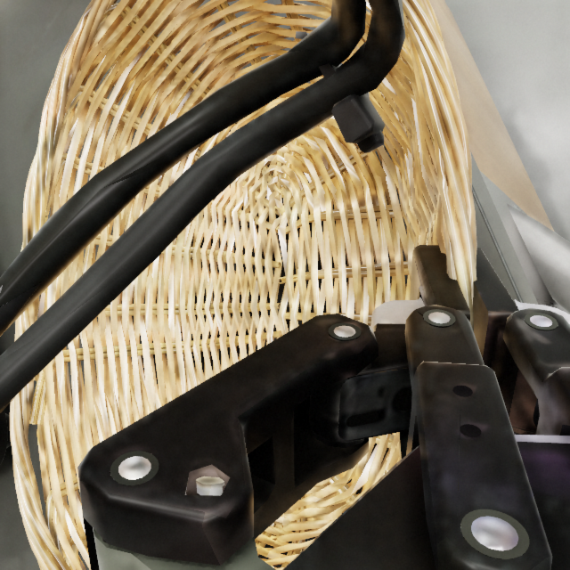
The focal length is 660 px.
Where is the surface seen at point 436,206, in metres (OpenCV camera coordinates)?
(0.038, -0.020, 0.167)

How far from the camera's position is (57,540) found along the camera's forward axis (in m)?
0.21

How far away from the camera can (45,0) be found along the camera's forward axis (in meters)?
0.32

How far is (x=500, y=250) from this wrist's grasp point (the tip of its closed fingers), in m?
0.05

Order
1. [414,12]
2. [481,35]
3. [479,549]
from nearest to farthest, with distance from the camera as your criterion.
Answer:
1. [479,549]
2. [414,12]
3. [481,35]

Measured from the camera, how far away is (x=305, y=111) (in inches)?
2.98

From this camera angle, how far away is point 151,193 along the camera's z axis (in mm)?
248

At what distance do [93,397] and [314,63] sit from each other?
0.630 feet

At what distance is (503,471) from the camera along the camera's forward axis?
0.262 ft

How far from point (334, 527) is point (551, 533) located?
0.03 m

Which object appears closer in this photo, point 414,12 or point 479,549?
point 479,549

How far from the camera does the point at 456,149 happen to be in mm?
147

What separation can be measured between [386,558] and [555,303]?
0.762ft

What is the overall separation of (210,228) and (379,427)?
143 mm

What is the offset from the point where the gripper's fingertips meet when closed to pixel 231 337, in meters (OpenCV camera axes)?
(-0.060, 0.020, 0.070)

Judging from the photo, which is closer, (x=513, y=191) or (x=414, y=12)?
(x=414, y=12)

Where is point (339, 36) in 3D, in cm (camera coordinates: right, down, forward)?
(0.5, -2.4, 6.5)

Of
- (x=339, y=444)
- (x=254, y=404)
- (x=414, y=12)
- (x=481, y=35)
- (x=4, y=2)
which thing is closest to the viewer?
(x=254, y=404)

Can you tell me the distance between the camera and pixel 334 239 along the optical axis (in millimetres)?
216

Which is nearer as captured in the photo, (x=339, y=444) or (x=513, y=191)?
(x=339, y=444)

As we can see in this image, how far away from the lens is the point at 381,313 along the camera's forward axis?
0.14 meters

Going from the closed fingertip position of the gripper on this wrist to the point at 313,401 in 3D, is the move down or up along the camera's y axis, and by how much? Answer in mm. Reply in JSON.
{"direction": "down", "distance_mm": 23}

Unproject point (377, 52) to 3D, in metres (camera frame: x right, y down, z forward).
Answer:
(0.009, -0.022, 0.063)

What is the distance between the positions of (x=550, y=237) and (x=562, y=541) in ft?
0.73

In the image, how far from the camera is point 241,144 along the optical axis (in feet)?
0.26

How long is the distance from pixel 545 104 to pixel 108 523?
1.09 metres

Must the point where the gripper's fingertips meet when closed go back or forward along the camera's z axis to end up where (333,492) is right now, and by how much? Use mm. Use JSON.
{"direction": "forward", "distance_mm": 44}
